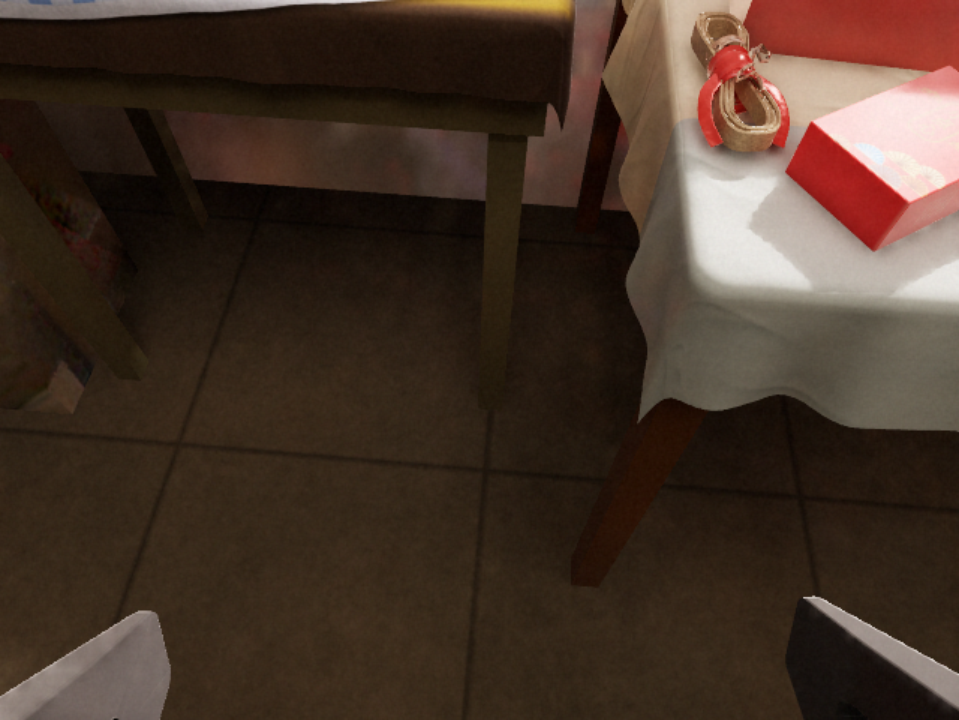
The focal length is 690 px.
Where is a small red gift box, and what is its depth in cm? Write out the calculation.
Pixel: (880, 164)
Edges: (863, 100), (915, 230)
Span in the image = √((915 - 863)² + (230 - 100)²) = 140 px
Actual span ≈ 8.6 cm
Depth = focal length × actual span / span in the image = 690 × 8.6 / 140 = 42.4 cm
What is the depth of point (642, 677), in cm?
94.4
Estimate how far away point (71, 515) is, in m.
1.052
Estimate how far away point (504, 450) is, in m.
1.124
